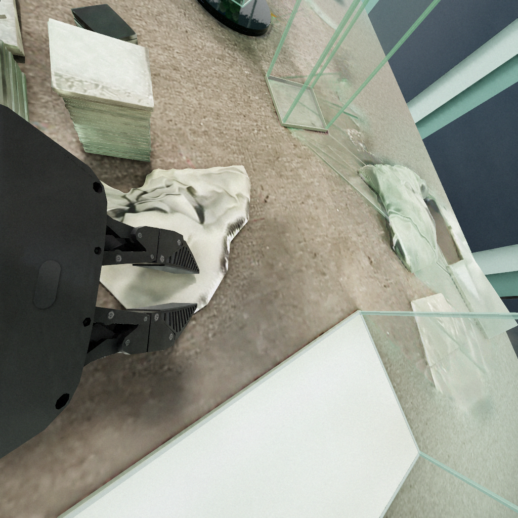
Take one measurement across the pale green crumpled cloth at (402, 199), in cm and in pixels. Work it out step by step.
True span ≈ 27.1 cm
Edge pixels: (386, 163), (432, 263)
Span in the image = √((432 − 386)² + (263 − 163)²) = 110 px
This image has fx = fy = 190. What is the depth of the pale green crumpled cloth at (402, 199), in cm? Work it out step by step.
Distance = focal length × true span ÷ span in the image = 190 × 27.1 ÷ 110 = 46.8 cm
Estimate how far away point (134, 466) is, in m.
0.18
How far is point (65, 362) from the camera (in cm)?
5.8
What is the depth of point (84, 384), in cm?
18.2
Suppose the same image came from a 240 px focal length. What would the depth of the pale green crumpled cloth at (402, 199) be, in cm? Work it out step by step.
Distance = focal length × true span ÷ span in the image = 240 × 27.1 ÷ 110 = 59.1 cm
